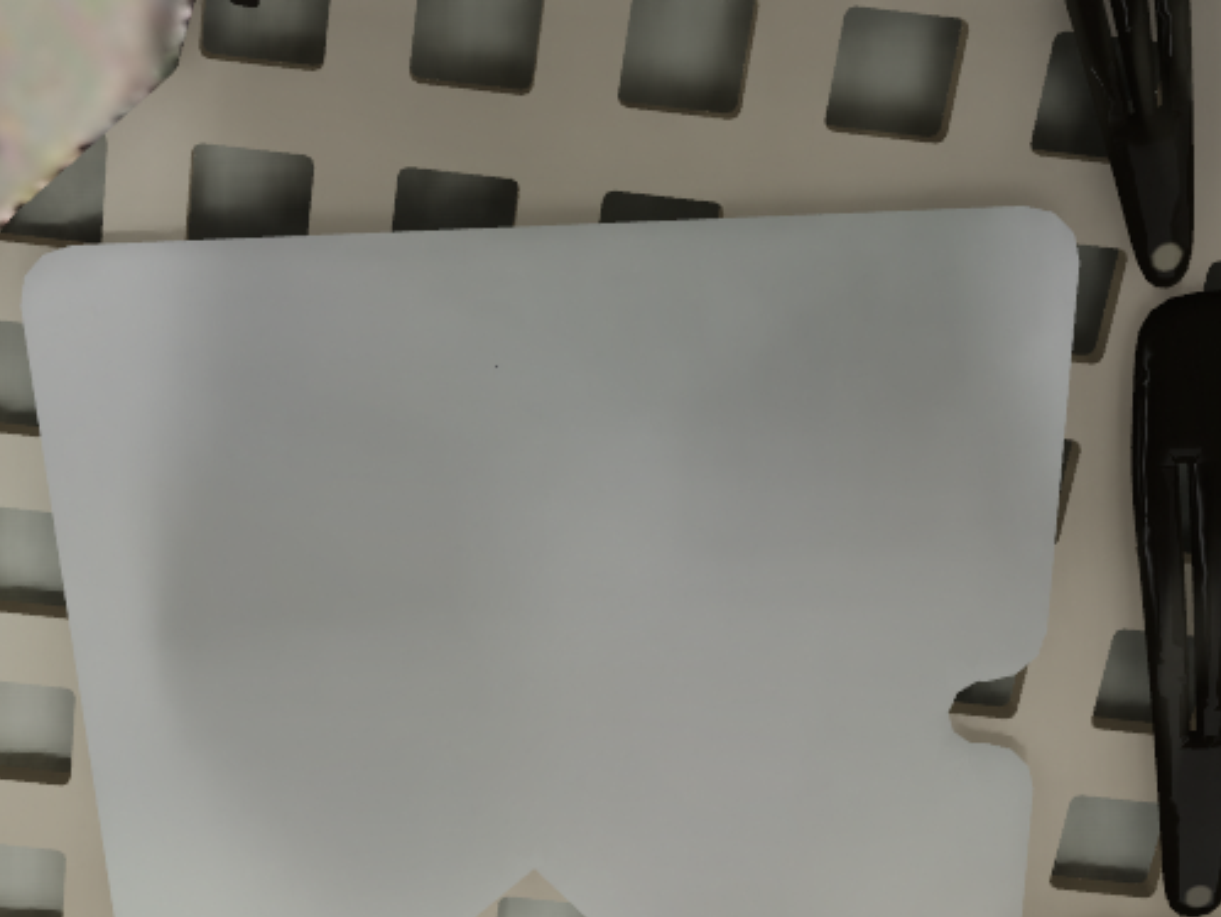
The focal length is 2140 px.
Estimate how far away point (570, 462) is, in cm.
15.2
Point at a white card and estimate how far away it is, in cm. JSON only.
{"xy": [601, 521], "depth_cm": 15.4}
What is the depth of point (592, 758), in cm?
16.1
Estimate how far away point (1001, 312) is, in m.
0.148
